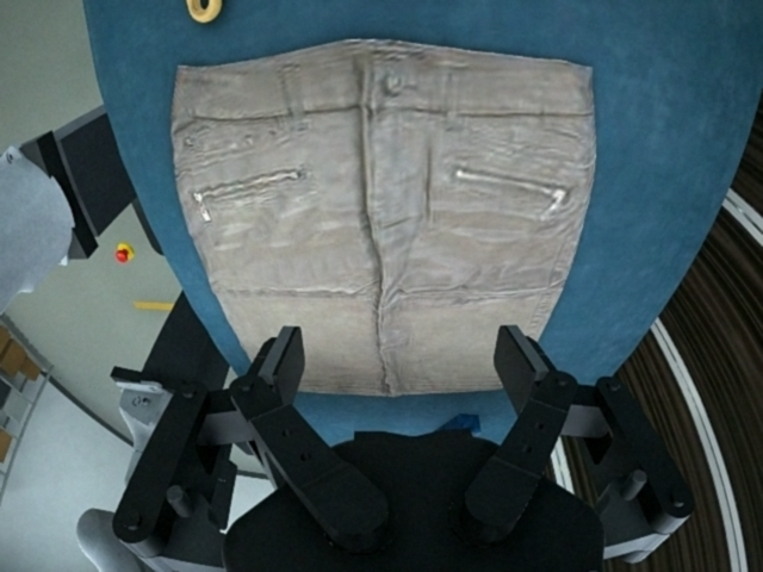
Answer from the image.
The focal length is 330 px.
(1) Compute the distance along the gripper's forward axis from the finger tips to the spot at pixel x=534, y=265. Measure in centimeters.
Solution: The gripper's remaining advance to be level with the spot at pixel x=534, y=265 is 20 cm.
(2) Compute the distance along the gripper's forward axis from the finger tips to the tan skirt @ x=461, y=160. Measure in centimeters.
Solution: The gripper's remaining advance to be level with the tan skirt @ x=461, y=160 is 15 cm.
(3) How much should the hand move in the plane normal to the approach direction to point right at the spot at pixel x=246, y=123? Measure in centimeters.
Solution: The alignment correction needed for the spot at pixel x=246, y=123 in gripper coordinates is 12 cm left and 11 cm up.
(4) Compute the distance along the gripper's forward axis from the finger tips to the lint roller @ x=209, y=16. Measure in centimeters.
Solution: The gripper's remaining advance to be level with the lint roller @ x=209, y=16 is 10 cm.
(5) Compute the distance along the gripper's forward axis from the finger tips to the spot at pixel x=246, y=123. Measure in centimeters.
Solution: The gripper's remaining advance to be level with the spot at pixel x=246, y=123 is 14 cm.
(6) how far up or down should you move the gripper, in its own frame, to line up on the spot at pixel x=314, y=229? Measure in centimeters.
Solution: For the arm to point straight at the spot at pixel x=314, y=229, its up/down shift in the gripper frame is 1 cm up.
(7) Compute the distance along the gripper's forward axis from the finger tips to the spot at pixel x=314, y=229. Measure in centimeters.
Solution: The gripper's remaining advance to be level with the spot at pixel x=314, y=229 is 18 cm.
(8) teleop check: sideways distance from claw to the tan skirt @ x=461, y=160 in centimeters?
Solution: Lining my fingers up with the tan skirt @ x=461, y=160 takes a sideways move of 6 cm right.
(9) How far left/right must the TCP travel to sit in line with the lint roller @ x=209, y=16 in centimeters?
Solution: The left/right displacement of the lint roller @ x=209, y=16 relative to the tool tip is 13 cm left.
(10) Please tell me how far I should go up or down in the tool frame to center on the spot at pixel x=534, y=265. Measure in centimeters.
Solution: The up/down offset of the spot at pixel x=534, y=265 from the tool axis, in gripper coordinates, is 3 cm down.
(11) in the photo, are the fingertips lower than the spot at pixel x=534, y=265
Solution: Yes.
